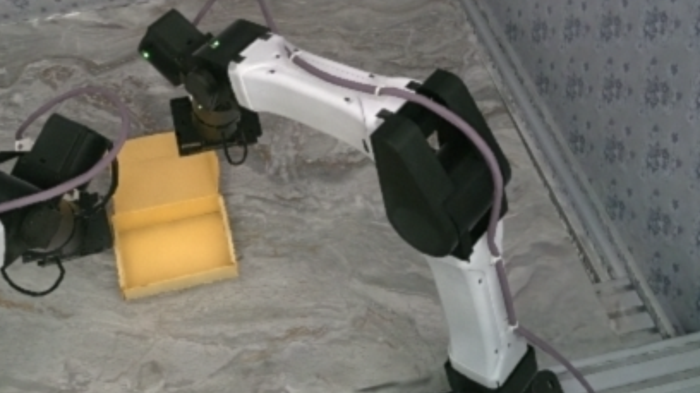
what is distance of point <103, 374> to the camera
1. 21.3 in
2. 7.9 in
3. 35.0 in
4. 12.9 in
3.
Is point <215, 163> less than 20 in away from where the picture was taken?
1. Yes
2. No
2.
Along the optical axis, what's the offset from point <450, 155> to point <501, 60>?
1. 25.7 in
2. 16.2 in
1.
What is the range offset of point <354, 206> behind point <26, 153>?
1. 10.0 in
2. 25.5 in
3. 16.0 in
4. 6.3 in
3.
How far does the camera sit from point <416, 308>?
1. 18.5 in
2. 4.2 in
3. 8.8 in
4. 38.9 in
4.
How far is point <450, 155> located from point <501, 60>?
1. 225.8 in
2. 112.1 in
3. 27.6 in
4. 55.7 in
3.
